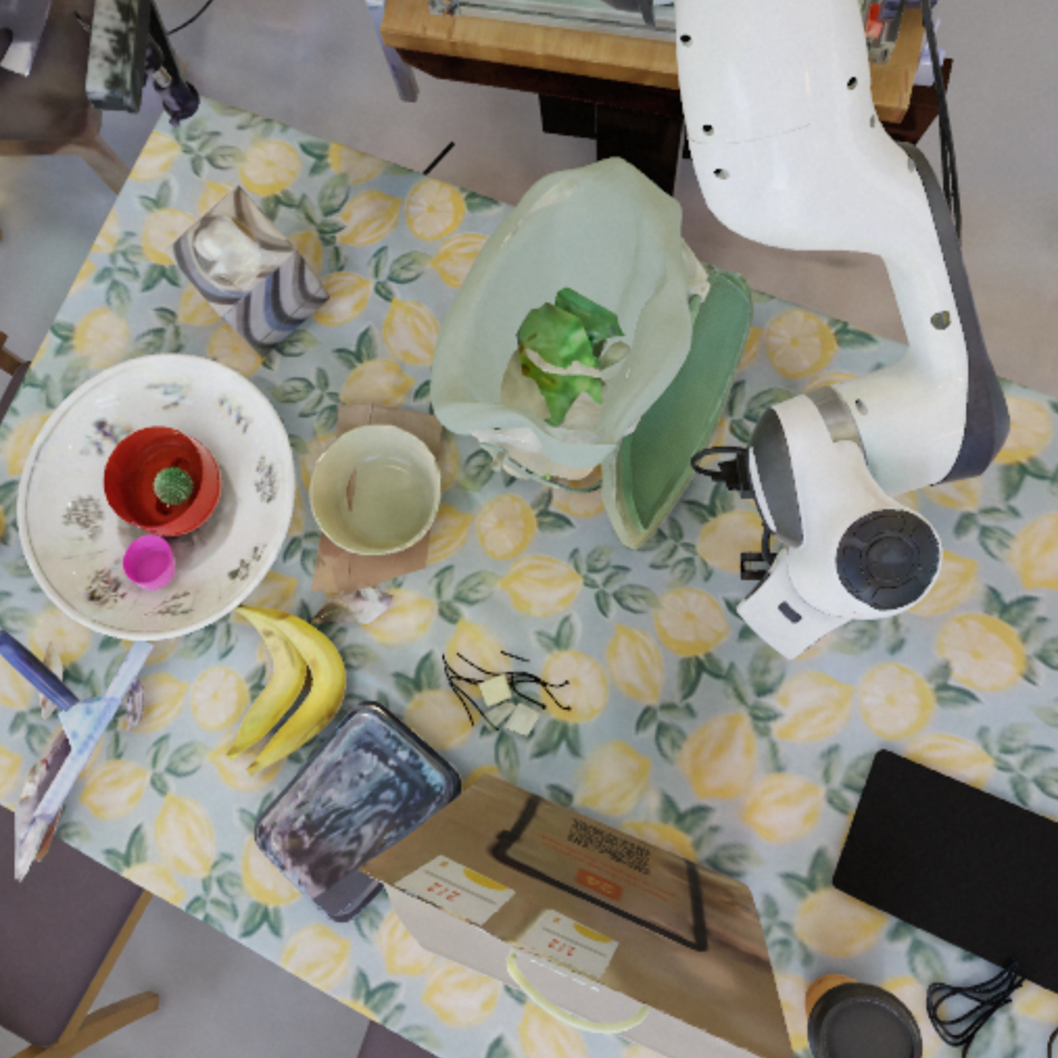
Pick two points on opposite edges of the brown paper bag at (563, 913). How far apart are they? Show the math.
Real size ≈ 30.7 cm
Opposite edges: (398, 843), (782, 1007)
Size in the image = sqrt((782 - 398)^2 + (1007 - 843)^2) = 418 px
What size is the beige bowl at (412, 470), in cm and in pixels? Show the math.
Real size ≈ 14.7 cm
Opposite edges: (308, 489), (441, 489)
Size in the image = 441 - 308 = 133 px
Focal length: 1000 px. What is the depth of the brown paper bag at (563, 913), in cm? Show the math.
Depth = focal length * real size / size in the image = 1000 * 30.7 / 418 = 73.4 cm
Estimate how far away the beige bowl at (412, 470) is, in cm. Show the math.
Depth = focal length * real size / size in the image = 1000 * 14.7 / 133 = 110.5 cm
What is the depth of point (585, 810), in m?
1.05
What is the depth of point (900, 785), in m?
1.00
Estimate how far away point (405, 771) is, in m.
1.03
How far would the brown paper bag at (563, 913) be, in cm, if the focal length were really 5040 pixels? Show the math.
Depth = focal length * real size / size in the image = 5040 * 30.7 / 418 = 370.2 cm
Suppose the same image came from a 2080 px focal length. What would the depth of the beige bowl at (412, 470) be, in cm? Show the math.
Depth = focal length * real size / size in the image = 2080 * 14.7 / 133 = 229.9 cm
